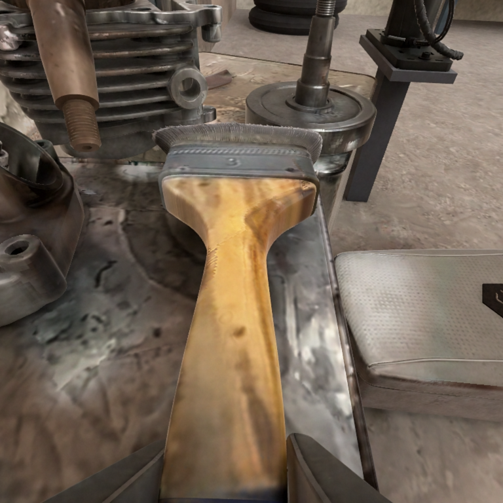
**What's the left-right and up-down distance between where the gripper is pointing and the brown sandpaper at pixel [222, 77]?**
Left by 28 millimeters, up by 224 millimeters.

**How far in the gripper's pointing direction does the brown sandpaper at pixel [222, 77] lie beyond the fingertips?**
~277 millimeters.

